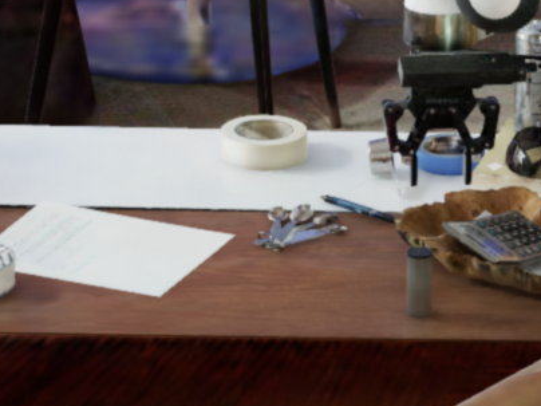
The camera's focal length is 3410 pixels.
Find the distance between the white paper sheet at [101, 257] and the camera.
14.0 feet.
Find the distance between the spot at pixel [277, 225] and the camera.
14.3 feet.
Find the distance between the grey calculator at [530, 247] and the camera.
13.8 feet.
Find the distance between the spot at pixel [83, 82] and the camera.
18.9 feet.
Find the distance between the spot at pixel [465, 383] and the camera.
13.3 feet.
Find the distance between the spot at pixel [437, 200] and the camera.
14.6 feet.
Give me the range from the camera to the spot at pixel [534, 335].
13.3 feet.
